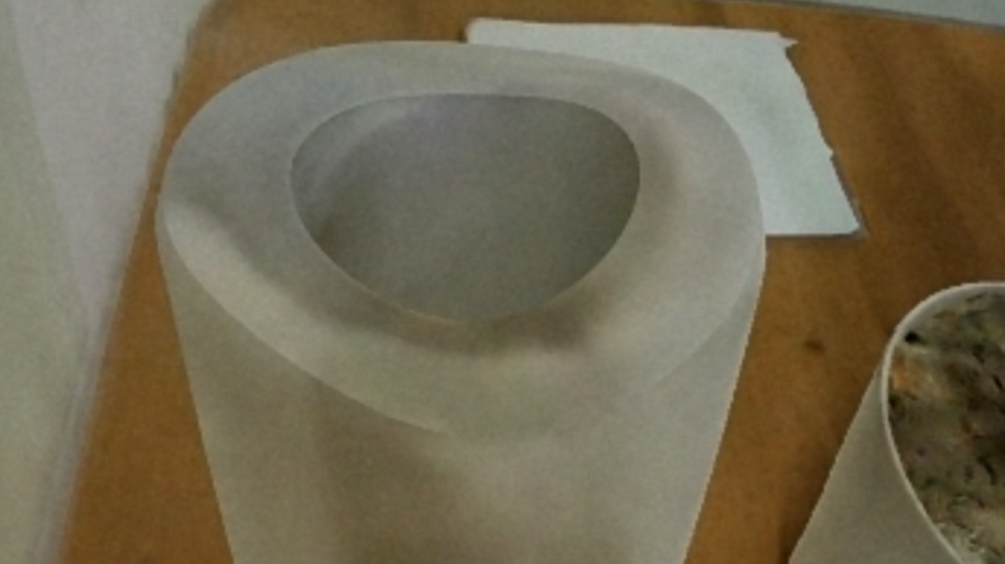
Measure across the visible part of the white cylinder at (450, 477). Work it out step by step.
Physical size ≈ 6.9 cm
Endpoints: (225, 531), (727, 413)
Size in pixels = sqrt((727 - 225)^2 + (531 - 413)^2) = 516 px
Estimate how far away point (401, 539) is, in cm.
12.9
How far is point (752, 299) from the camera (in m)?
0.12
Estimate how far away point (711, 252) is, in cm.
12.2
